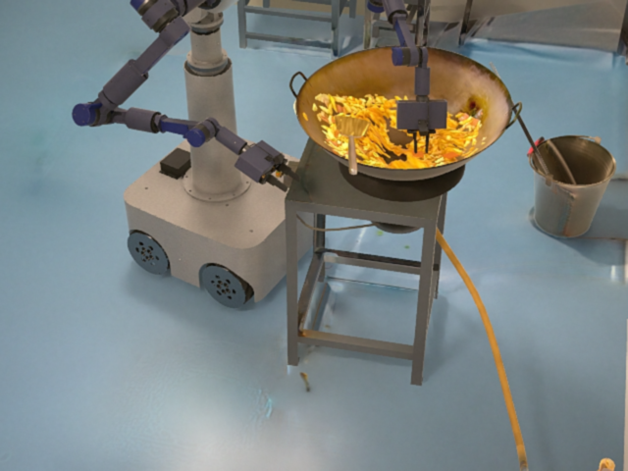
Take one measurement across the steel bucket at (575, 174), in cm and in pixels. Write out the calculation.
Real size ≈ 39.4 cm
Edges: (570, 135), (574, 236)
Size in the image = sqrt((574 - 570)^2 + (236 - 135)^2) = 101 px
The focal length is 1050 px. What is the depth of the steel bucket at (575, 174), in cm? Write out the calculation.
Depth = focal length * real size / size in the image = 1050 * 39.4 / 101 = 409.6 cm
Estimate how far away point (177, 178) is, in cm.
386.7
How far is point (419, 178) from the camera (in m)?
3.031
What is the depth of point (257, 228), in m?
3.654
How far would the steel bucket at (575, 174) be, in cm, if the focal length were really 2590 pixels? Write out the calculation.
Depth = focal length * real size / size in the image = 2590 * 39.4 / 101 = 1010.4 cm
